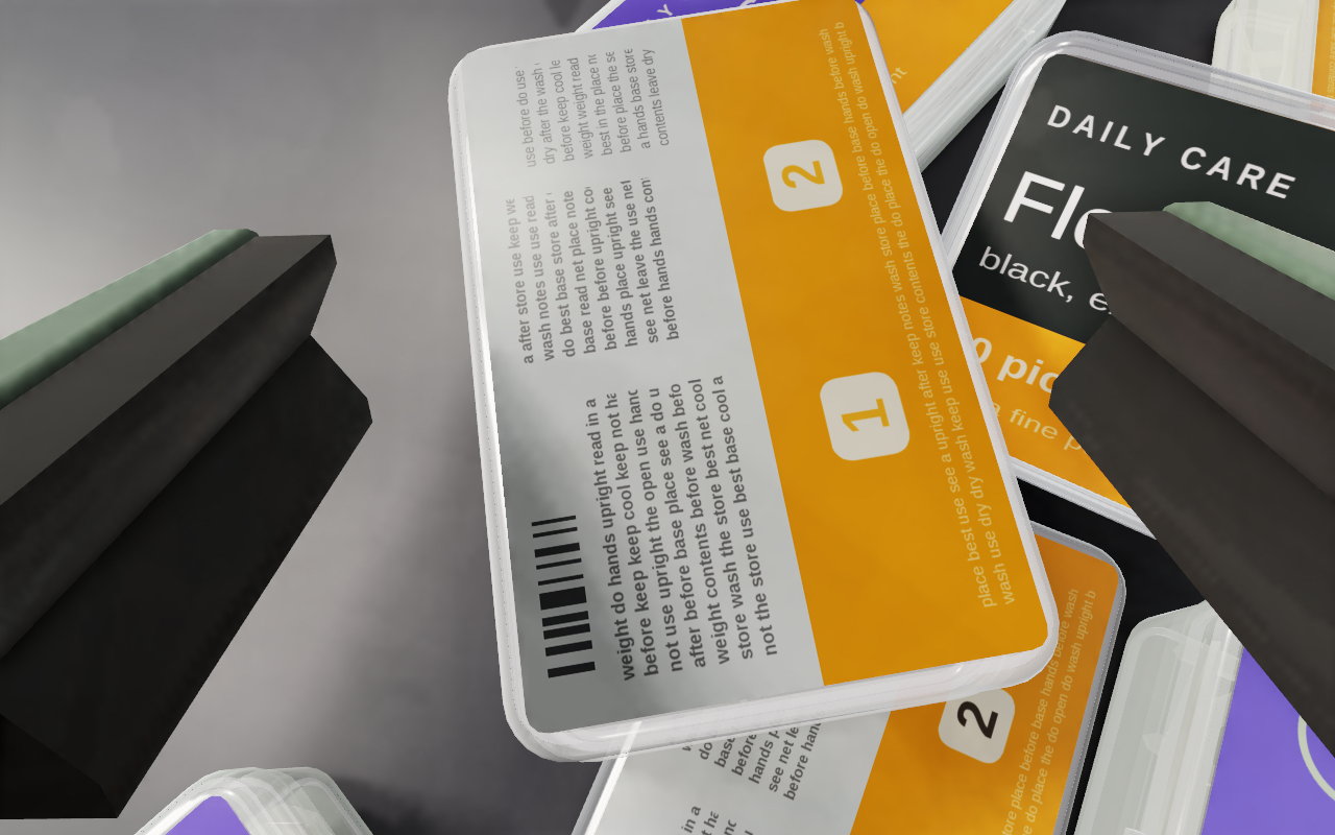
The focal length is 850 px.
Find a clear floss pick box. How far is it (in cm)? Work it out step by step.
Location: (699, 453)
Endpoints: (476, 415), (969, 329)
Apparent size = sqrt((969 - 476)**2 + (415 - 329)**2) = 500 px
True size ~ 5.3 cm
Distance = focal length * true size / apparent size = 850 * 5.3 / 500 = 9.0 cm
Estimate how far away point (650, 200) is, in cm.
9.8
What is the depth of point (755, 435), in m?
0.09
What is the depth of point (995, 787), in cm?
10.3
